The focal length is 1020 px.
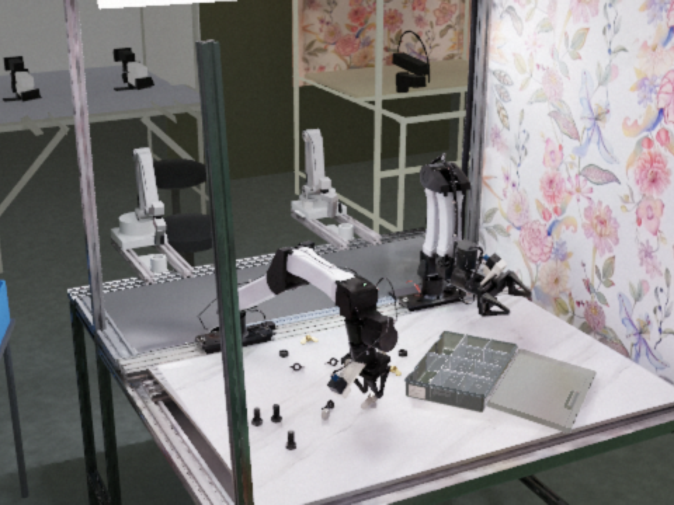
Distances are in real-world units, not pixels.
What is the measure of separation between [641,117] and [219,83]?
4.302ft

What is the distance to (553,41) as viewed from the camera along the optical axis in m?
2.782

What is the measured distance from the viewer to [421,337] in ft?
8.952

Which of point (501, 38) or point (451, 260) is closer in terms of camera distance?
point (451, 260)

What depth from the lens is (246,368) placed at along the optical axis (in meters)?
2.557

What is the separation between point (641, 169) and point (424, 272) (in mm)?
662

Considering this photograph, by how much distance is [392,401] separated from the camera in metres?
2.400

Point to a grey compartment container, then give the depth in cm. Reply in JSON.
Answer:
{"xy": [523, 375], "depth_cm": 248.0}

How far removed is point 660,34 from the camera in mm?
2418

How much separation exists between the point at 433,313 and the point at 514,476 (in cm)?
75.3

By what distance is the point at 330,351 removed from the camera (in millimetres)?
2647

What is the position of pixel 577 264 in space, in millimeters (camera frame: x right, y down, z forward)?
(668, 33, 2842)

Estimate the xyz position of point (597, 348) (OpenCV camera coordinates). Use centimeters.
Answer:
(67.8, 25.0, 266.8)

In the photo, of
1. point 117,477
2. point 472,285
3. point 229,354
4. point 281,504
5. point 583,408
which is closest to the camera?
point 229,354

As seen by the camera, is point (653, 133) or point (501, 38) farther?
point (501, 38)

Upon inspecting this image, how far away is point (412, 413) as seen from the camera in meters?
2.352

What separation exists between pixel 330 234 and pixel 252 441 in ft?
4.158

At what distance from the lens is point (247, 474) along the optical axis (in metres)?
1.874
